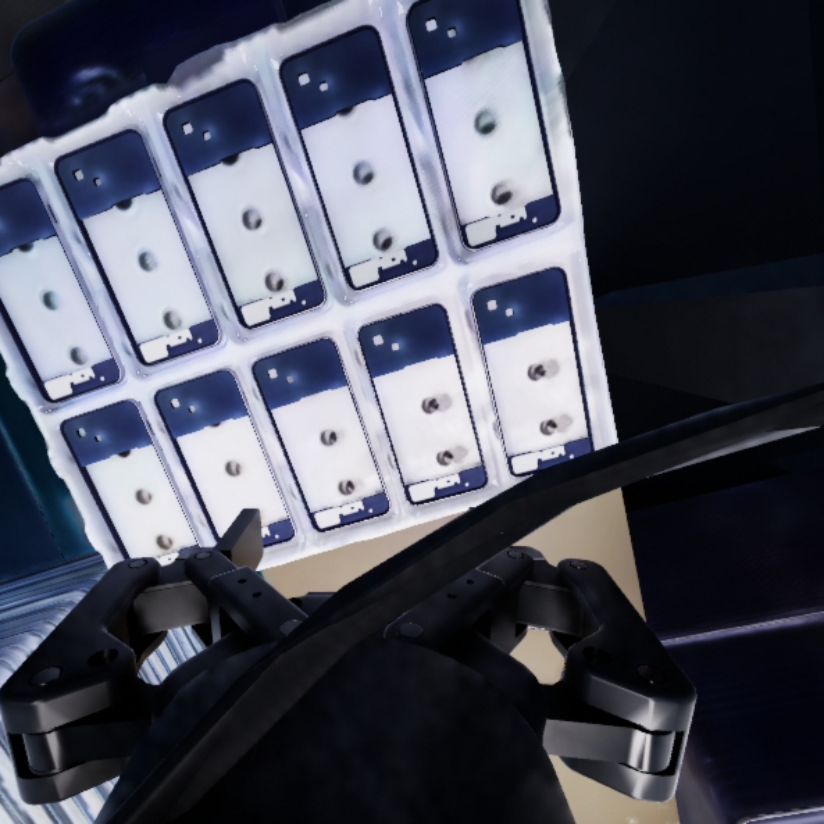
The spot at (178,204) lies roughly 29.8 cm from the fingertips.
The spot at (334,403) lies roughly 20.5 cm from the fingertips.
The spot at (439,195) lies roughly 26.1 cm from the fingertips.
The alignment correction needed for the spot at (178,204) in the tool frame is 14.6 cm left and 17.3 cm up.
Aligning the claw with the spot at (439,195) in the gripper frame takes 5.1 cm right and 17.7 cm up.
